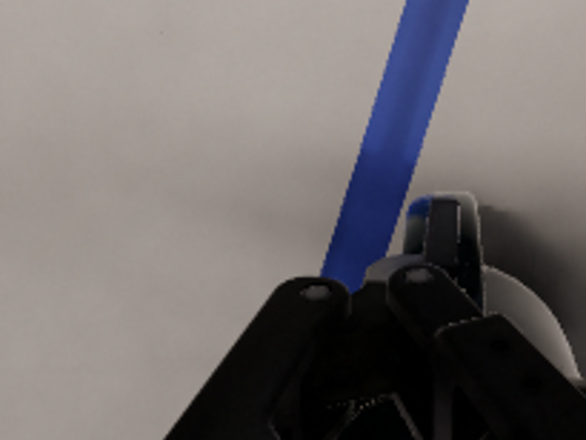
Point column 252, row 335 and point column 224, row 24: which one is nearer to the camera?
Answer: That's point column 252, row 335.
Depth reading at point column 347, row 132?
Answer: Depth: 261 mm.
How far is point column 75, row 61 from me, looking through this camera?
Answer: Depth: 282 mm.
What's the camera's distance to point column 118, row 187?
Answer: It's about 292 mm away.
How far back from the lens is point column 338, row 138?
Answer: About 263 mm.
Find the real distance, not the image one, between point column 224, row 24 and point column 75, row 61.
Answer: About 63 mm apart.
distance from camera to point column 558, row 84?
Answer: Depth: 233 mm.
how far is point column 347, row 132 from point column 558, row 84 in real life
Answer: 88 mm or so.
